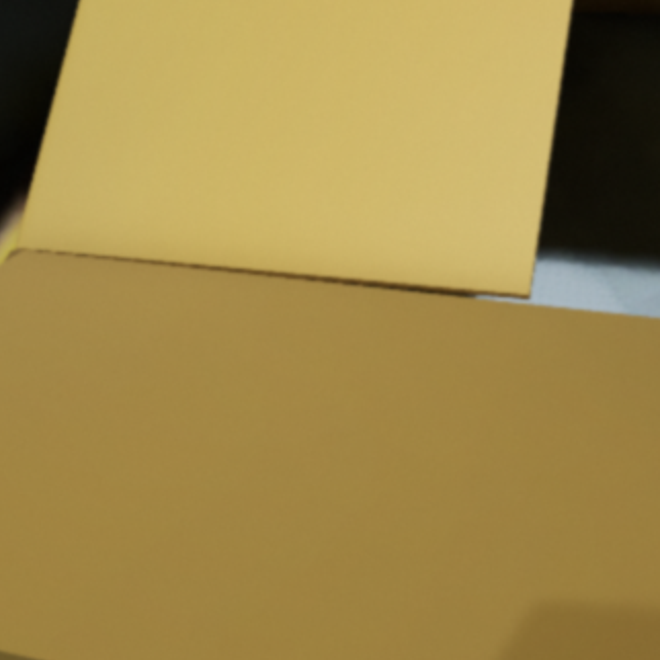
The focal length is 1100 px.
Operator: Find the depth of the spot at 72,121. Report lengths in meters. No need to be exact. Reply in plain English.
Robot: The spot at 72,121 sits 0.30m from the camera.
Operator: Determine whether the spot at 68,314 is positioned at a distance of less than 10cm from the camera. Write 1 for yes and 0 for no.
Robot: 0
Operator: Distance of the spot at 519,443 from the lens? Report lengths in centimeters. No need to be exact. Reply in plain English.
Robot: Along the camera's viewing axis, the spot at 519,443 is 19cm out.
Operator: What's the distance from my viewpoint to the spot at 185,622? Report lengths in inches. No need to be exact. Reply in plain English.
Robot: The z-distance from the camera to the spot at 185,622 is 6in.
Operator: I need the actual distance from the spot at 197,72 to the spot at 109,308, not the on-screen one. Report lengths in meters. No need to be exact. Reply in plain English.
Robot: The segment joining the spot at 197,72 and the spot at 109,308 has a length of 0.08m.
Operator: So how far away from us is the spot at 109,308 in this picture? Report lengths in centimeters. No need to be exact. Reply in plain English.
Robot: In camera coordinates, the spot at 109,308 has a depth of 25cm.
